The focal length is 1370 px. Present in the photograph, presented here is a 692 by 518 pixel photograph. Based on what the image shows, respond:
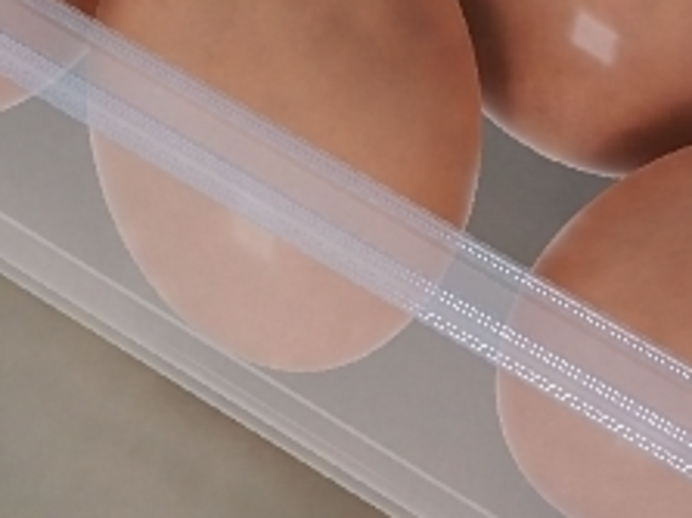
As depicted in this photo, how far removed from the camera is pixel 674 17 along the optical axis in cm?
14.6

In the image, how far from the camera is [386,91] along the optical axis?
5.20 inches

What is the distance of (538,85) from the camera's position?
0.153 m

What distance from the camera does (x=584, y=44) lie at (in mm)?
148

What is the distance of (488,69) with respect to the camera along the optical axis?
15.7 centimetres

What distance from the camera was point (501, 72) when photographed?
0.510ft

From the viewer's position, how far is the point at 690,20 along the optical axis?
0.146 metres

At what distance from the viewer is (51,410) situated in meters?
0.157

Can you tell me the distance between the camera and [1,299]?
163 millimetres
